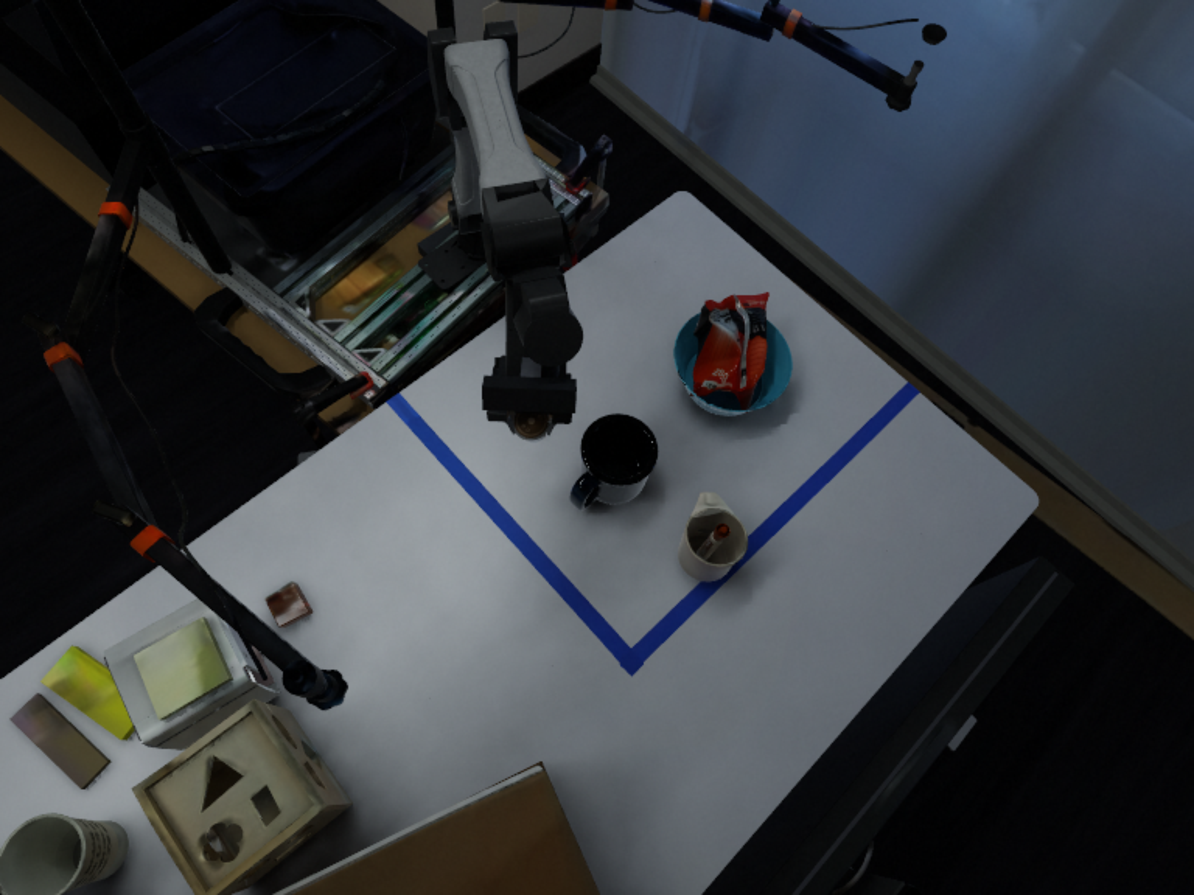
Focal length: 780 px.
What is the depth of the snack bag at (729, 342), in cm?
112.1
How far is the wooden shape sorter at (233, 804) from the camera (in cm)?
82.1
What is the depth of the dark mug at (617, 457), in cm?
110.1
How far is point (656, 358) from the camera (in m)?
1.214
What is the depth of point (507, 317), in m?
0.800
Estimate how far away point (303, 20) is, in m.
1.201
